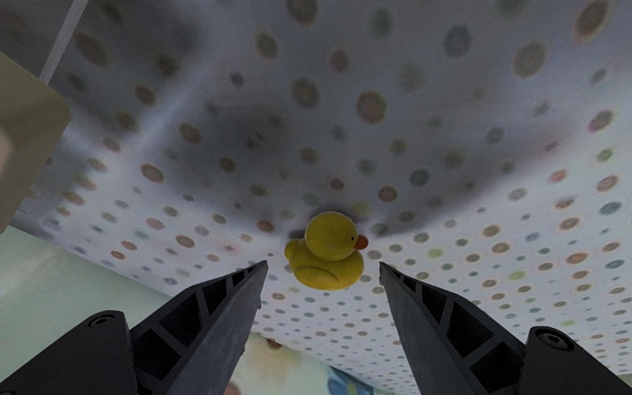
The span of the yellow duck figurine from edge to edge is 0.035 meters.
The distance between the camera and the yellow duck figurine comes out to 0.105 meters.
